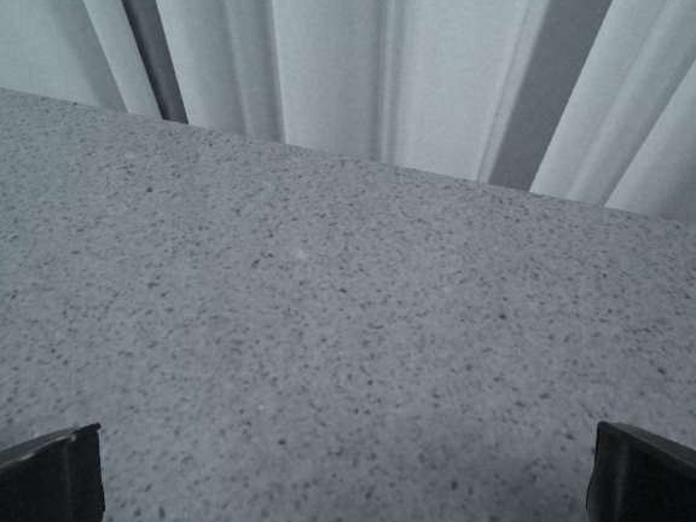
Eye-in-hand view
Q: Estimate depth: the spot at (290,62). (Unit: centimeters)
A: roughly 32.8 cm
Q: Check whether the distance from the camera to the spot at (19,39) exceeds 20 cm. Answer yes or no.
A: yes
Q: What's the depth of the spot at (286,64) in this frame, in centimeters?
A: roughly 33.0 cm
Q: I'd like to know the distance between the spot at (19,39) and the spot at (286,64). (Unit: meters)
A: roughly 0.249 m
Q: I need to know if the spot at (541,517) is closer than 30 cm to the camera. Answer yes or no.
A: yes
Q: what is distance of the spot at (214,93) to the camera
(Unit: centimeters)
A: roughly 38.1 cm
